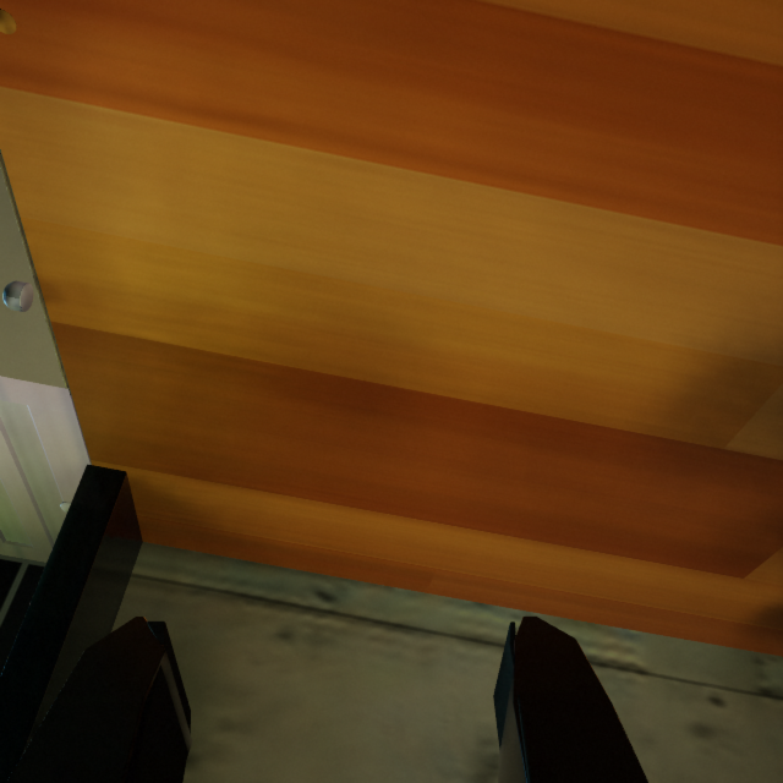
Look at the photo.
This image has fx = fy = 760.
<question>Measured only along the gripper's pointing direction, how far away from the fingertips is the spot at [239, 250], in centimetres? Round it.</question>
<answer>7 cm</answer>
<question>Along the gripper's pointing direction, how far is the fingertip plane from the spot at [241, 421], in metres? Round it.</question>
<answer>0.08 m</answer>
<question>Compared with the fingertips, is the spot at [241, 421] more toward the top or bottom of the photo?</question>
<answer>top</answer>
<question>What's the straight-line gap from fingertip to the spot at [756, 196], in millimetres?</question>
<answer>104 mm</answer>
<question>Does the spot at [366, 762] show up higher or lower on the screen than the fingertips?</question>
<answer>lower</answer>
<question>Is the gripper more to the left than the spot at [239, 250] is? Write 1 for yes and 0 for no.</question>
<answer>0</answer>
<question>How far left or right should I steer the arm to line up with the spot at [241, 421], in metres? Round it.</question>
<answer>left 0.03 m</answer>
